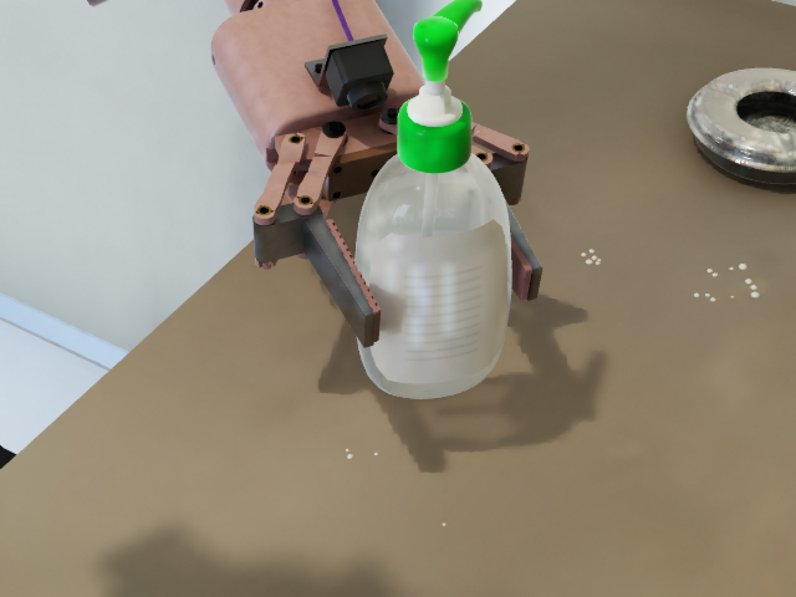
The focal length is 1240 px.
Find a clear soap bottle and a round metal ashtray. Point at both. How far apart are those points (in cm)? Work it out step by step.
Clear soap bottle: pixel (435, 295), depth ≈ 50.7 cm
Round metal ashtray: pixel (720, 97), depth ≈ 73.5 cm
Difference across the image ≈ 21.1 cm
Depth difference = 73.5 - 50.7 = 22.8 cm
Distance = sqrt(difference across the image^2 + depth difference^2) = sqrt(21.1^2 + 22.8^2) = 31.1 cm
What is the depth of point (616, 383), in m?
0.599
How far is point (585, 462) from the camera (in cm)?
56.3
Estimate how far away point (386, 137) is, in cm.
56.7
